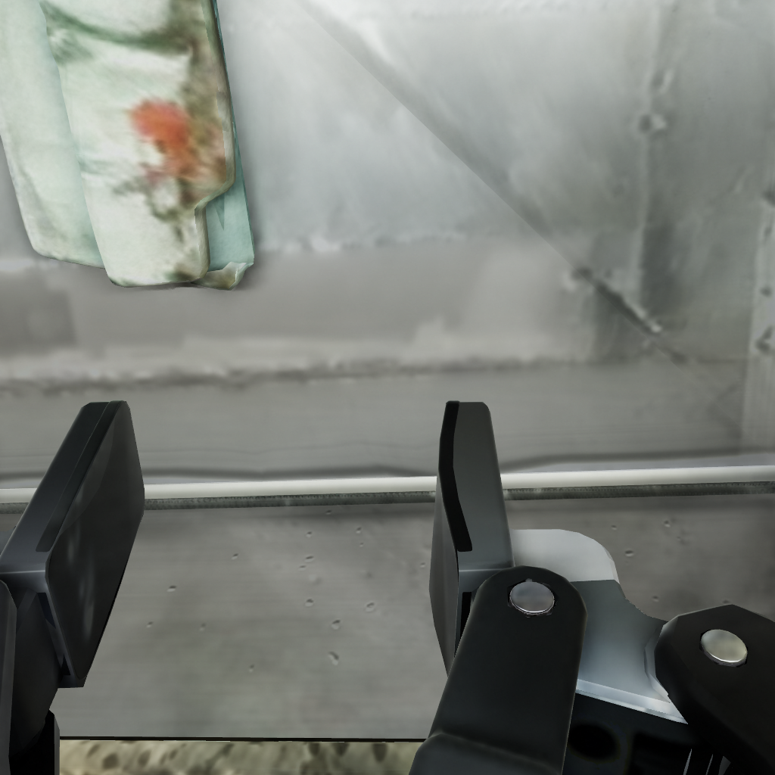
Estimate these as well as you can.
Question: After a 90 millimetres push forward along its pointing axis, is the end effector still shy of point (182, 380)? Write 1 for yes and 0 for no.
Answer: 1

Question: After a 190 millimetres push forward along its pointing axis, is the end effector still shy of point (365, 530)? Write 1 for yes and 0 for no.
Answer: 0

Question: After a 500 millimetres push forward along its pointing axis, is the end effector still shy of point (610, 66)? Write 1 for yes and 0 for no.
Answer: 0

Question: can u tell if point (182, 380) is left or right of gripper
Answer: left

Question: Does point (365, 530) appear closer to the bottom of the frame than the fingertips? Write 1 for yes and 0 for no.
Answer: 1

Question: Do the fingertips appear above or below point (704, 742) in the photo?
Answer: above

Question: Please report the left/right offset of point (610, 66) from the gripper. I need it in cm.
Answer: right 9.3

